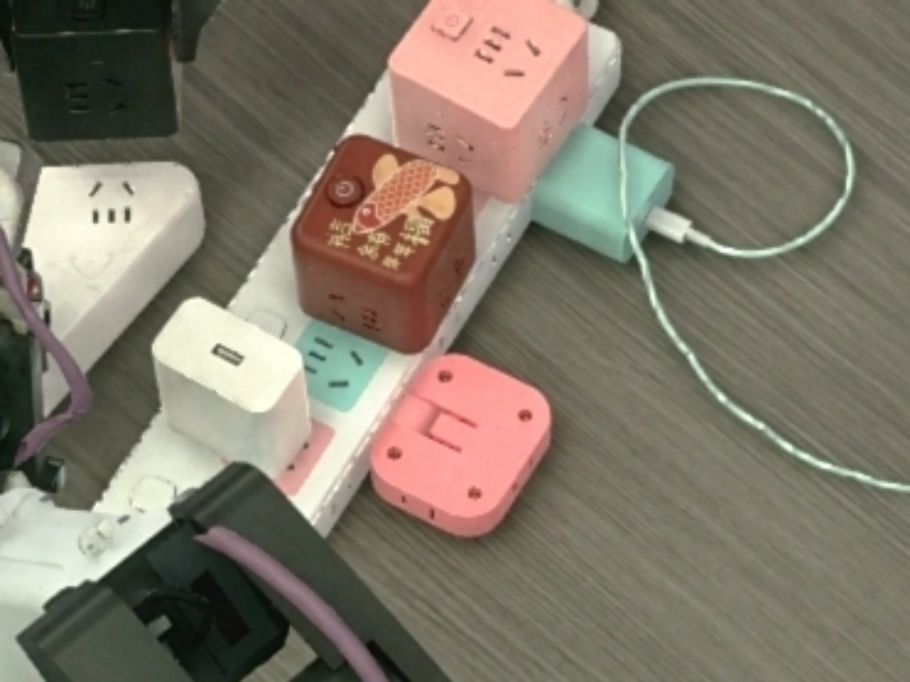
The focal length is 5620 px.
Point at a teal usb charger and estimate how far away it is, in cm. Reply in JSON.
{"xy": [589, 204], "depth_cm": 222.2}
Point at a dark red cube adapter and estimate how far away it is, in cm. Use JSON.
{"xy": [366, 229], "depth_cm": 215.2}
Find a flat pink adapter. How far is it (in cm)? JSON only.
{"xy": [452, 418], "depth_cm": 218.9}
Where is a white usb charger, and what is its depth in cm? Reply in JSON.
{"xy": [221, 403], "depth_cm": 213.1}
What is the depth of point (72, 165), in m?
2.27
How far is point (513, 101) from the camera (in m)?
2.17
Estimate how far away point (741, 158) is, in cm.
226.3
